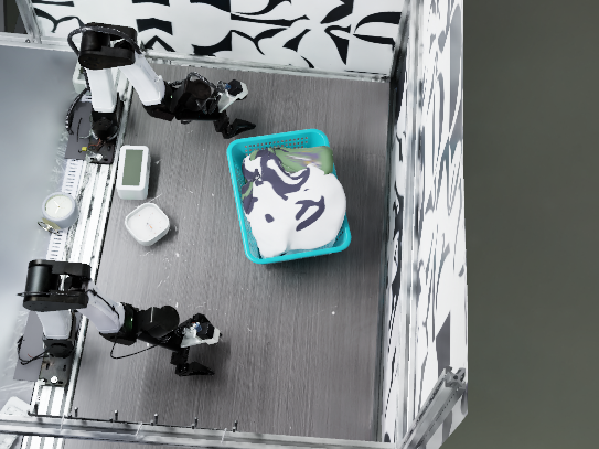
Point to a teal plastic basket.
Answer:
[344, 241]

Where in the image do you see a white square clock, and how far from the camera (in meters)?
(139, 220), 2.335 meters

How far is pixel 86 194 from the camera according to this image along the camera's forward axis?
94.82 inches

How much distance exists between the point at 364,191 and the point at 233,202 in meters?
0.350

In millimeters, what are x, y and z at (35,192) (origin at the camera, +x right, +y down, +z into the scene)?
(-686, -83, 2405)

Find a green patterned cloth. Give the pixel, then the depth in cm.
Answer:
(314, 153), 234.5 cm

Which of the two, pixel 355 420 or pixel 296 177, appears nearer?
pixel 355 420

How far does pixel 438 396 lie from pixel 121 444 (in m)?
1.062

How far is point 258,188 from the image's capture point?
2.314m

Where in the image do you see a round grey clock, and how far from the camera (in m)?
(63,216), 2.318 m

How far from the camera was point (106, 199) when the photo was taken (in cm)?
240.5

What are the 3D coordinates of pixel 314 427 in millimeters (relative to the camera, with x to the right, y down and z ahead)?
(36, 478, 2151)

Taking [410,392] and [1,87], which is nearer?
[410,392]

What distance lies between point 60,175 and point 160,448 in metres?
0.780

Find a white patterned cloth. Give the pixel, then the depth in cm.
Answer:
[309, 225], 225.6 cm

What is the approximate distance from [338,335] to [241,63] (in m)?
0.891

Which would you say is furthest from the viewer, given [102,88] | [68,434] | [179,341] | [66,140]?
[66,140]

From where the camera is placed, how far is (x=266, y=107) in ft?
8.366

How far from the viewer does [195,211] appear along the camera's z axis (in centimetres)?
239.8

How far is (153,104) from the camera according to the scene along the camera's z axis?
2305 millimetres

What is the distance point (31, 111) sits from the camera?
251.5 centimetres

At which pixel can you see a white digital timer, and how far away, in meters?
(136, 182), 2.367 meters

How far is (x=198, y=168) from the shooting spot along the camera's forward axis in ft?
8.058
